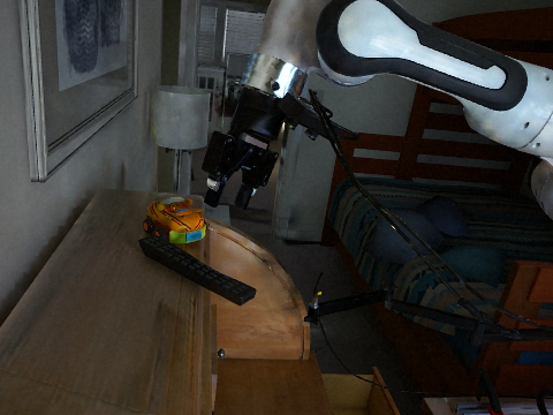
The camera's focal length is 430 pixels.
> What's the 3D distance the spot at pixel (366, 65) to the black bar at (194, 270)? Round it.
37 cm.
> How far into the scene is the orange toy car at (176, 219), counting from the camera? Round it.
74 cm.
> Now find how far the orange toy car at (176, 219) is from the spot at pixel (543, 203). Round it.
57 cm.
> What distance is the lamp at (180, 127) from the camera at? Round it.
179 cm.
> Please compute the straight-line distance between the lamp at (180, 127) and the spot at pixel (61, 31). Round it.
108 cm.
> Find the real distance, not the image one, between the spot at pixel (506, 380) and the spot at pixel (386, 15). Round it.
152 cm.
